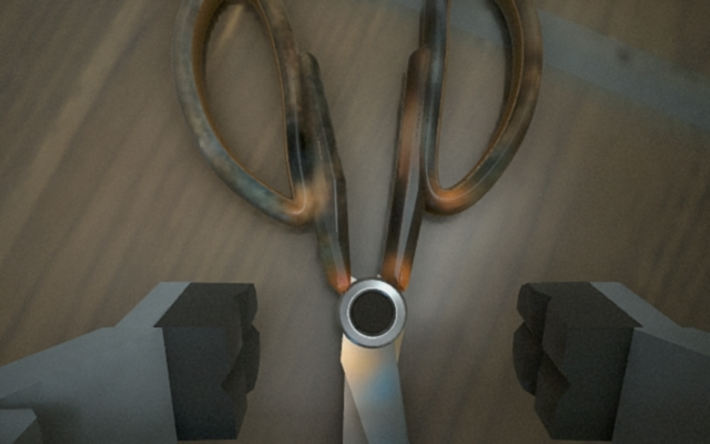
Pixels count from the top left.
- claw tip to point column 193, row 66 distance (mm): 106
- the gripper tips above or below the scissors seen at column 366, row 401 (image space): above
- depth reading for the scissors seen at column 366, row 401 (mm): 128
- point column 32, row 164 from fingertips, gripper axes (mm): left: 111, then up: 14, then forward: 77
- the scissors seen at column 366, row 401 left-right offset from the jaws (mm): left: 2
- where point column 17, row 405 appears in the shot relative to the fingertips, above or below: below
